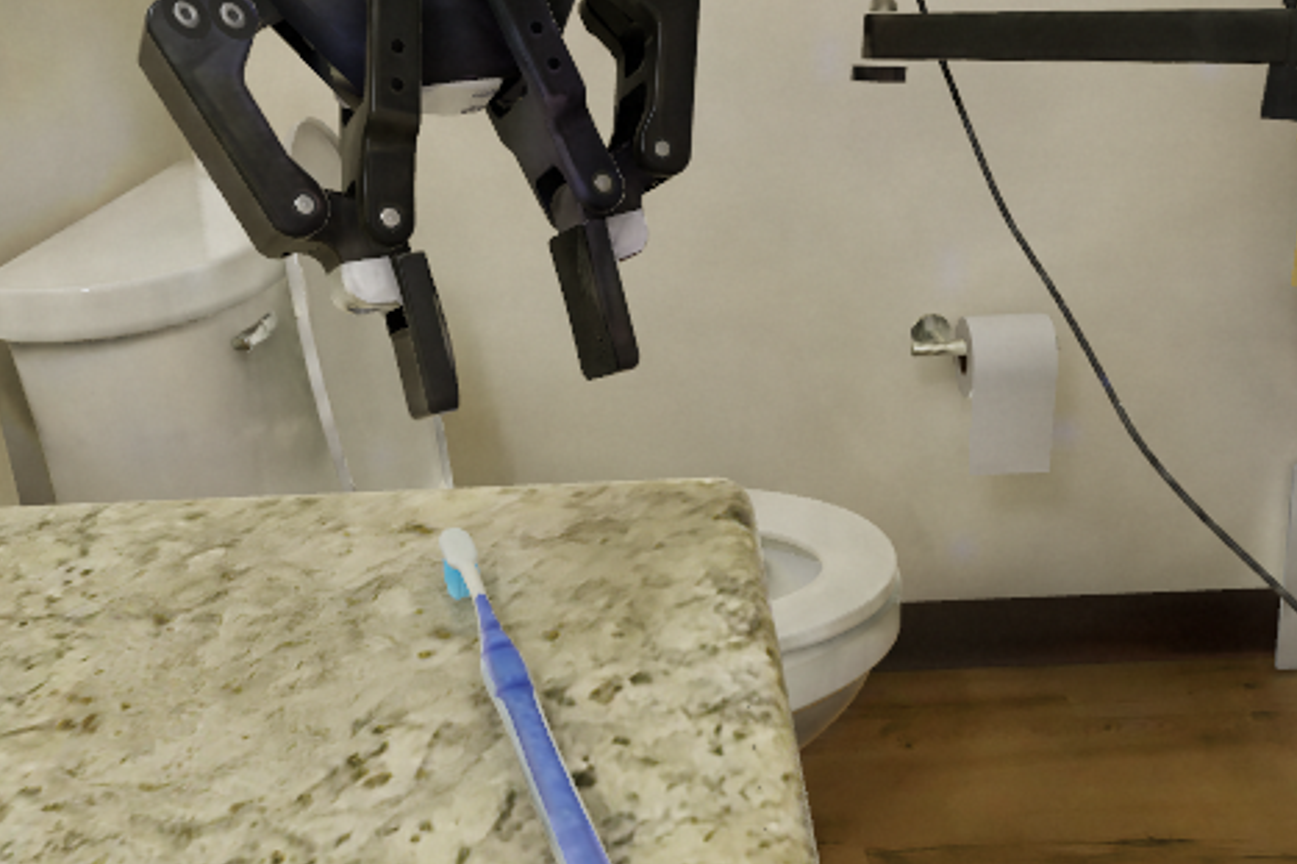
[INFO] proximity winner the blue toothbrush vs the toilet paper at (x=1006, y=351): The blue toothbrush
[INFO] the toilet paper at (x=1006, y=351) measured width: 10.7 cm
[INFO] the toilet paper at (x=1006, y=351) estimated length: 19.6 cm
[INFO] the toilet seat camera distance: 116.3 cm
